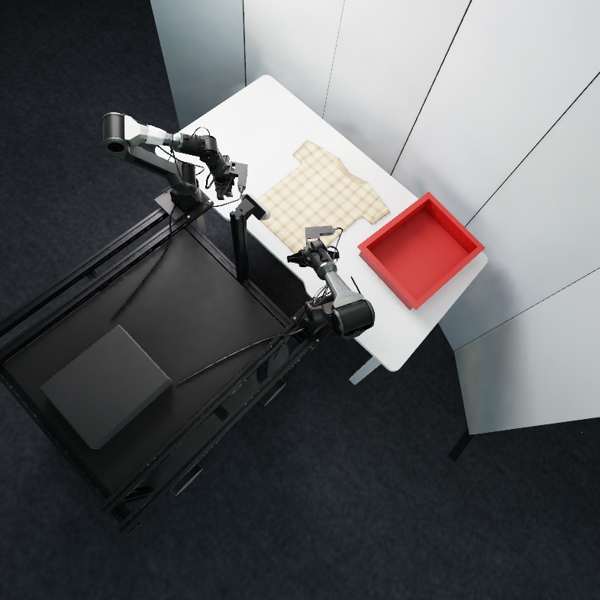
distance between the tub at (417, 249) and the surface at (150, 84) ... 6.7 feet
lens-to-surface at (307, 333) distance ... 5.0 feet
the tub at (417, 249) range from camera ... 5.6 feet
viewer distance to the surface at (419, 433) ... 7.3 feet
